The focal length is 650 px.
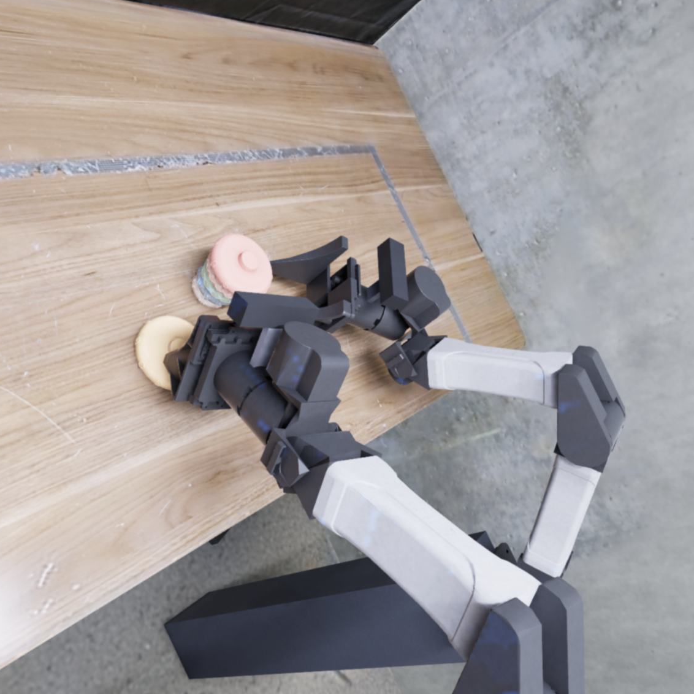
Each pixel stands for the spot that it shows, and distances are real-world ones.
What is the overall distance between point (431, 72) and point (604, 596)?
1226 millimetres

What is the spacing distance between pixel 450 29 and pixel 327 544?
141.7 cm

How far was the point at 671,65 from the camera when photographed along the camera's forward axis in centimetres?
113.9

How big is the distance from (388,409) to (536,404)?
562mm

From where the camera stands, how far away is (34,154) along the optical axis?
2.486ft

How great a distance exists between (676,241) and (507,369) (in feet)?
1.964

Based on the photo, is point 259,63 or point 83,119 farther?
point 259,63

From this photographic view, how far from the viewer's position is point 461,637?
0.445 metres

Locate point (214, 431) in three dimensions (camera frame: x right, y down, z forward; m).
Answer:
(-0.160, 0.101, 0.786)

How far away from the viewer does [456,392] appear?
61.75 inches

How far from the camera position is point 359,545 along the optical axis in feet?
1.724

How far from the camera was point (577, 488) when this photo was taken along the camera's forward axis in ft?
2.727

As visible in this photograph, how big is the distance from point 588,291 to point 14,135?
1.051 meters

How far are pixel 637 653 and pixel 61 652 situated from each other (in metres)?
1.249

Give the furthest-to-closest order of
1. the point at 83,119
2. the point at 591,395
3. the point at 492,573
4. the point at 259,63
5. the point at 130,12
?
the point at 259,63, the point at 130,12, the point at 83,119, the point at 591,395, the point at 492,573

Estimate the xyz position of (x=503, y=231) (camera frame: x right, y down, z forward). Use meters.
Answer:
(0.338, -0.249, 1.399)

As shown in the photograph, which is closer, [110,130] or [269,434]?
[269,434]

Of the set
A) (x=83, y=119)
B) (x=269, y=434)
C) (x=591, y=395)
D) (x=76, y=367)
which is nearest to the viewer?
(x=269, y=434)

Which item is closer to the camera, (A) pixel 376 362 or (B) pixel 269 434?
(B) pixel 269 434

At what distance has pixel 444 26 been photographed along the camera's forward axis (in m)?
1.369

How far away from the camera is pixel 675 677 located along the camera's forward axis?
140.6 centimetres

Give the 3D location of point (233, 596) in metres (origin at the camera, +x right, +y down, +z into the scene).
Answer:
(-0.256, 0.563, 1.474)

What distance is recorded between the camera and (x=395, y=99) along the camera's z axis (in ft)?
4.627
